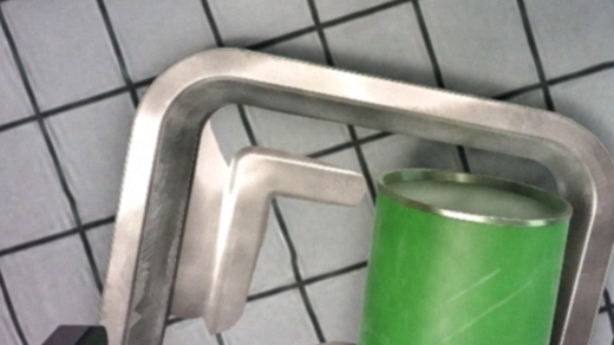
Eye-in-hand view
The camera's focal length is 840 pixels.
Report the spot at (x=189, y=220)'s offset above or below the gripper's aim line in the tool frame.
2.2 cm down

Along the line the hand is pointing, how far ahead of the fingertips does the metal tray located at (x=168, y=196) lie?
17.0 cm

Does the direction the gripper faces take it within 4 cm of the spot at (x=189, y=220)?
No

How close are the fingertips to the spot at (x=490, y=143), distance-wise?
17.8 cm

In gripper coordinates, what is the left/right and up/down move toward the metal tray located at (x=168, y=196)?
7.4 cm to the left / 1.1 cm down

